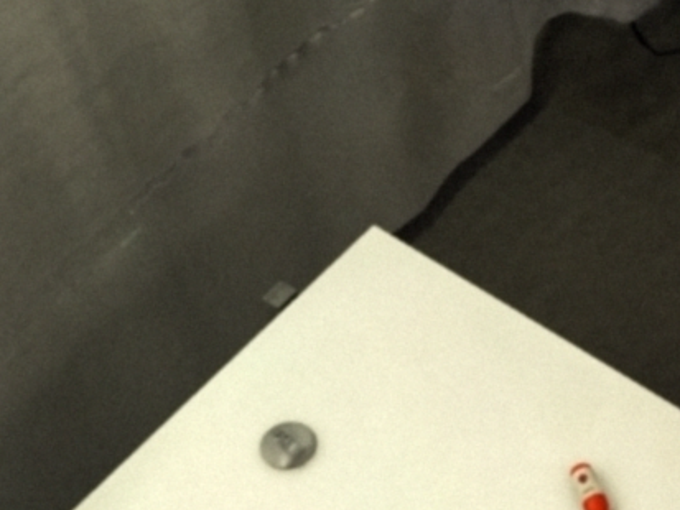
Between the spot at pixel (425, 272) and the spot at pixel (349, 53), the one that lies farther from the camera is the spot at pixel (349, 53).
The range from the camera to the spot at pixel (479, 101) is 4.7m.
From the viewpoint of this photo, the spot at pixel (274, 277) is 4.5m away.
The spot at pixel (652, 336) lies at roughly 4.5m from the camera.
The spot at pixel (498, 130) is at a depth of 4.9m.
The range from the camera to the spot at pixel (275, 273) is 4.5m.
The actual distance between the spot at pixel (349, 53) and the spot at pixel (498, 130) is close to 0.6m.
